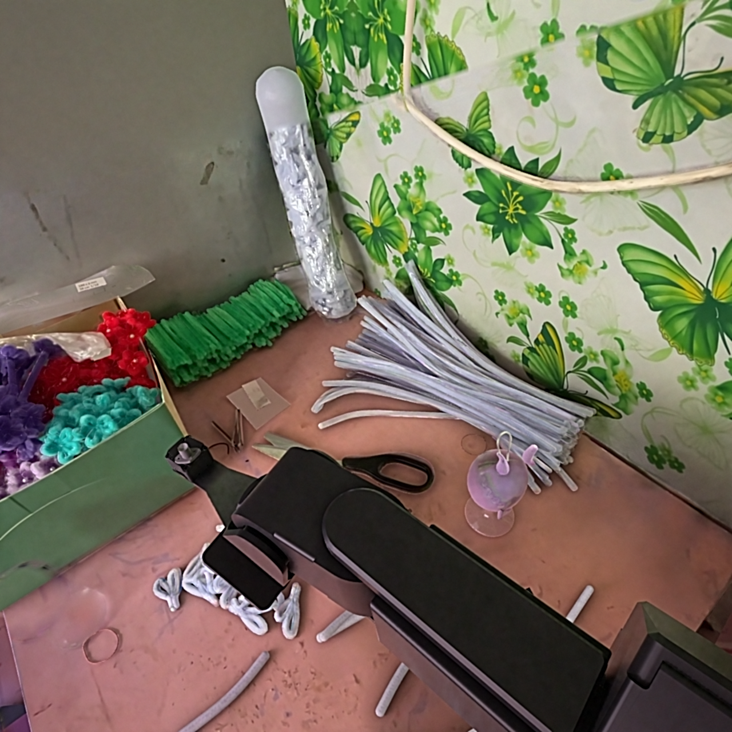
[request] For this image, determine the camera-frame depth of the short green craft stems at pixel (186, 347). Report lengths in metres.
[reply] Close to 0.652 m.
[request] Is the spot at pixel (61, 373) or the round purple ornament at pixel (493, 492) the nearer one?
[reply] It looks like the round purple ornament at pixel (493, 492) is nearer.
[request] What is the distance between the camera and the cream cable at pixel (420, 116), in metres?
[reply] I'd say 0.470 m.
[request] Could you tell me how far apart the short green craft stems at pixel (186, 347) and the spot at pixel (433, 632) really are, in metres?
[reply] roughly 0.536 m
